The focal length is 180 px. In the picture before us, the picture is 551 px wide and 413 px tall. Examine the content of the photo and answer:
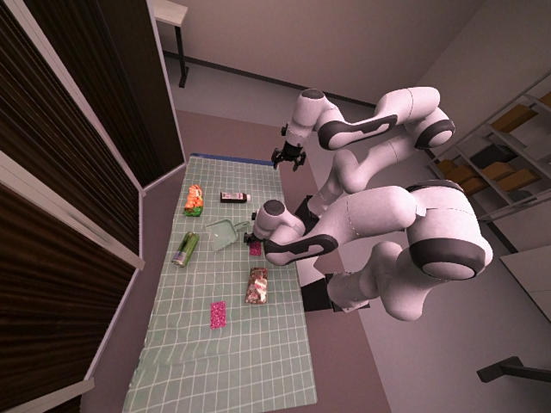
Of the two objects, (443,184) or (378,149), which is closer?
(443,184)

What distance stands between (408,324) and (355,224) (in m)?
1.92

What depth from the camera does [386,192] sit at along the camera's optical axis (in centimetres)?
35.6

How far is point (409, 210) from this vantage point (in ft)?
1.10

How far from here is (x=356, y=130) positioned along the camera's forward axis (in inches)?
21.89

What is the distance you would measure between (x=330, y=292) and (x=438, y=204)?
2.153 ft

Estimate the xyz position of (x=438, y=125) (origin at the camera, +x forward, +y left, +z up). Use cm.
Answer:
(60.2, -55.9, 27.9)

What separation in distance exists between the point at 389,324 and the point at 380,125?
1.79 metres

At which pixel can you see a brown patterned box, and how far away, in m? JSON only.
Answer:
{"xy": [259, 284], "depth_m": 0.765}

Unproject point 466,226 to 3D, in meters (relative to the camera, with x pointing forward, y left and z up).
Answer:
(0.307, -0.333, -0.035)

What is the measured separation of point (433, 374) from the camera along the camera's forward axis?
1445 mm

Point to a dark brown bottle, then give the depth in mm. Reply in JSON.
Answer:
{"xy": [240, 197], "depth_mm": 973}

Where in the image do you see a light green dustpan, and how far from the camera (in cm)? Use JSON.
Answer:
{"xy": [226, 229], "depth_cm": 89.6}

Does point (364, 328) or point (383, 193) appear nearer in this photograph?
point (383, 193)

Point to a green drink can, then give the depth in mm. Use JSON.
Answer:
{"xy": [192, 237], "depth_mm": 774}

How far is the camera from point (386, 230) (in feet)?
1.20

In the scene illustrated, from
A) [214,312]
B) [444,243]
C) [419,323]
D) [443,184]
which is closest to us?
[444,243]

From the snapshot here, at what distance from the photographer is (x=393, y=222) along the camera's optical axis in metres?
0.35

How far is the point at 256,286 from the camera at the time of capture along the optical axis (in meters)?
0.76

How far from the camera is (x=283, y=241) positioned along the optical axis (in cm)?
54.1

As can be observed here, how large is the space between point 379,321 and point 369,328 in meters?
0.13
